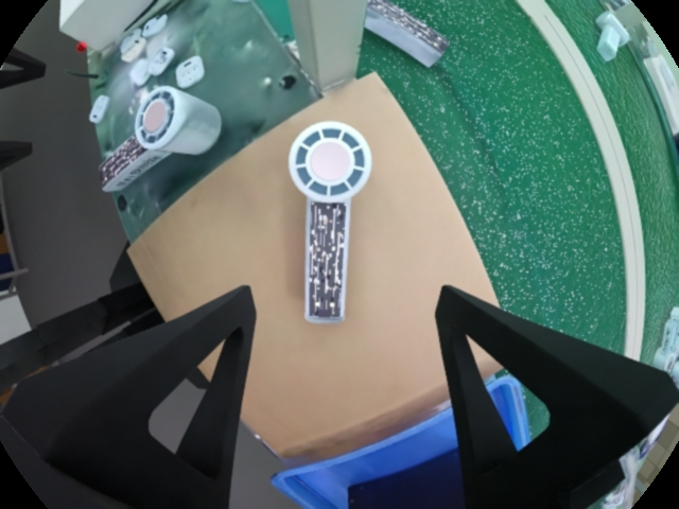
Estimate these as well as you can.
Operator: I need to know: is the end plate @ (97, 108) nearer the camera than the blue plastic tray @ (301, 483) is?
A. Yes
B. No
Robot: A
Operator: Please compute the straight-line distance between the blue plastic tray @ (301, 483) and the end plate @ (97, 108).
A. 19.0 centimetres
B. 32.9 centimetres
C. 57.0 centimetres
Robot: C
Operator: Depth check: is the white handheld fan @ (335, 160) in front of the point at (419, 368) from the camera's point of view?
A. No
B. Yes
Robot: B
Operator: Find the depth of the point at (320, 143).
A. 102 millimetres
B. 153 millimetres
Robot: B
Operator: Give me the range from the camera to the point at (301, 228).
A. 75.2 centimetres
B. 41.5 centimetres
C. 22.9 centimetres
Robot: C
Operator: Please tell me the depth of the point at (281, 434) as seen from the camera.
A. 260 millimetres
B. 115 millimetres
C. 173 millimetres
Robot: A
